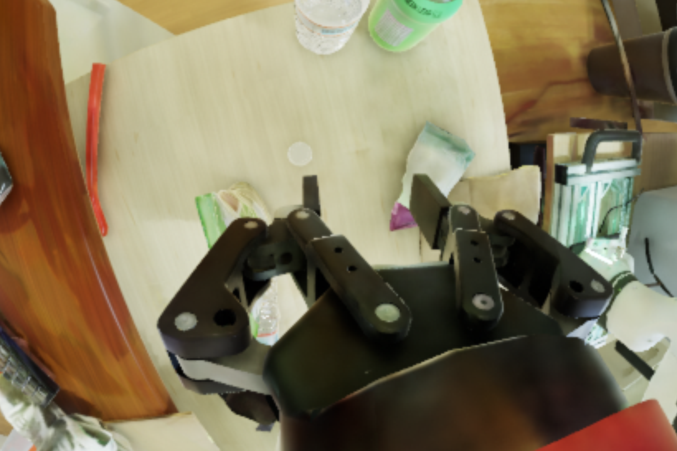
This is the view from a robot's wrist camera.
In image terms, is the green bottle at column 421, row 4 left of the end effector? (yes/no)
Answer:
no
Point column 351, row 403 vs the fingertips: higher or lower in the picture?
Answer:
In the picture, point column 351, row 403 appears lower than the fingertips.
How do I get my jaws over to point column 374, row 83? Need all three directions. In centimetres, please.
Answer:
Point column 374, row 83 is 6.2 centimeters right, 1.7 centimeters up and 27.0 centimeters forward.
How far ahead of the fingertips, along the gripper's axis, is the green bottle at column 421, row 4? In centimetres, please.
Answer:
Roughly 12.3 centimeters ahead of the tips.
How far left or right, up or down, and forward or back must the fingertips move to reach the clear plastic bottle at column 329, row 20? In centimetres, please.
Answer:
0.8 centimeters left, 8.7 centimeters up and 13.1 centimeters forward from the fingertips.
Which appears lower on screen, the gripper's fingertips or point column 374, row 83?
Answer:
The gripper's fingertips are lower in the shot.
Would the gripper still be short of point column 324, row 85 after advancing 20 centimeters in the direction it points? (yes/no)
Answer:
yes
